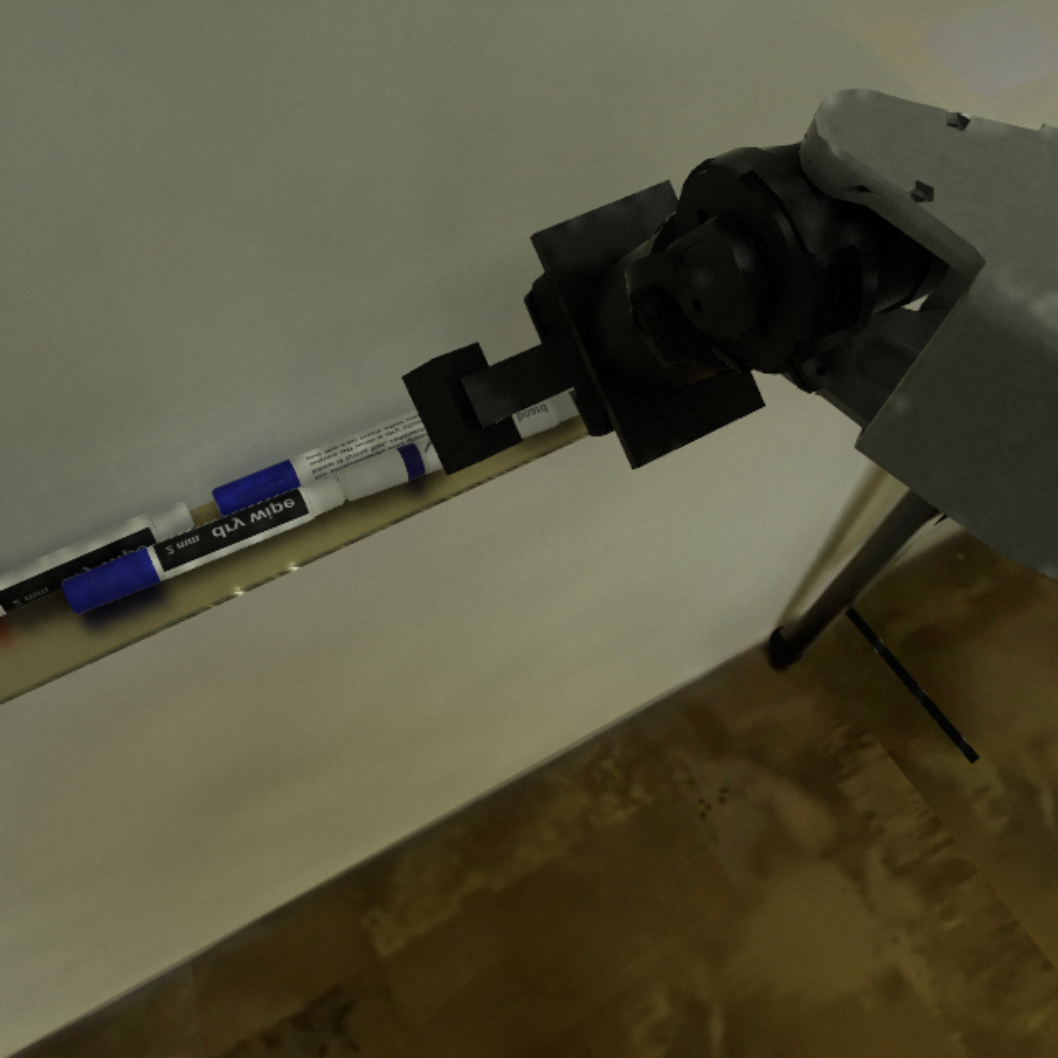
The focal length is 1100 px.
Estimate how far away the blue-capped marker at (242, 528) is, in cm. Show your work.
Actual span ~ 9.6 cm
Edges: (154, 564), (342, 488)
Span in the image = sqrt((342 - 154)**2 + (564 - 488)**2) = 203 px
Depth = focal length * actual span / span in the image = 1100 * 9.6 / 203 = 52.0 cm
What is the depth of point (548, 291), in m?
0.450
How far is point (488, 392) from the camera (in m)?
0.413
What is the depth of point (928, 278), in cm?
32.9
